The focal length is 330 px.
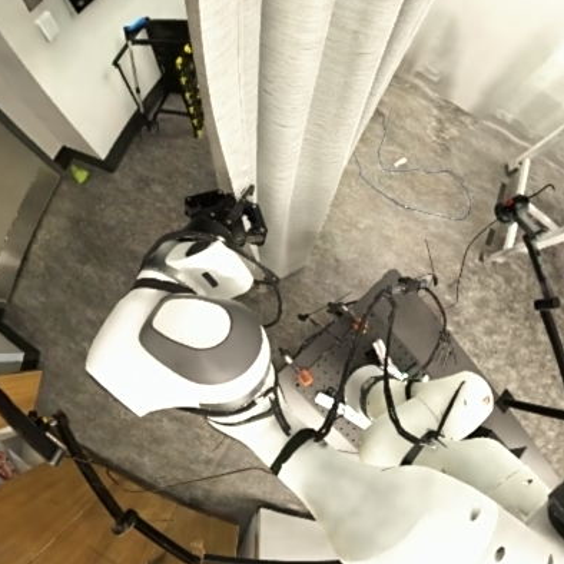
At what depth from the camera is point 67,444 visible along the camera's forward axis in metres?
0.454

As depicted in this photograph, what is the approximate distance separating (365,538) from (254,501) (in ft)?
5.690

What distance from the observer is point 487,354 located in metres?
1.690

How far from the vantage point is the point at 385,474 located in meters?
0.202

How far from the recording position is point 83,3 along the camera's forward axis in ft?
2.644

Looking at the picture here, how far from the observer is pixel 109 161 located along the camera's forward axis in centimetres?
164.6

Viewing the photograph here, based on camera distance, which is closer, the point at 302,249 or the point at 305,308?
the point at 302,249

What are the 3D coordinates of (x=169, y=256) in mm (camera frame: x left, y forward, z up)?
(118, 327, 25)

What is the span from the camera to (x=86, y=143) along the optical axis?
4.665 ft

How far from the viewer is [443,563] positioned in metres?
0.120

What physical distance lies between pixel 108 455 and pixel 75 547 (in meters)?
0.811

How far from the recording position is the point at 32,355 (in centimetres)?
149.4

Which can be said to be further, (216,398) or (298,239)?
(298,239)

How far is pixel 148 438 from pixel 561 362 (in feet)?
6.008

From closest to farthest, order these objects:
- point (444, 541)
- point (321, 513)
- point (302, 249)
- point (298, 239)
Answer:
point (444, 541)
point (321, 513)
point (298, 239)
point (302, 249)

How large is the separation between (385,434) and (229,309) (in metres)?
0.337

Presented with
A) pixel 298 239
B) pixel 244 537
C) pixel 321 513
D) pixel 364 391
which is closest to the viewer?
pixel 321 513

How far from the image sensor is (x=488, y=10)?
1114 mm

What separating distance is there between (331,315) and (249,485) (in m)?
1.047

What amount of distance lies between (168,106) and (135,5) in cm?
76.7

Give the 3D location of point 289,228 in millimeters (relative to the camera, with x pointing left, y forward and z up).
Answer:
(-26, 1083, 180)

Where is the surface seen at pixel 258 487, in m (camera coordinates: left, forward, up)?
(0.152, 1.530, -1.116)

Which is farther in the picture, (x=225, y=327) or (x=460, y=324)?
(x=460, y=324)
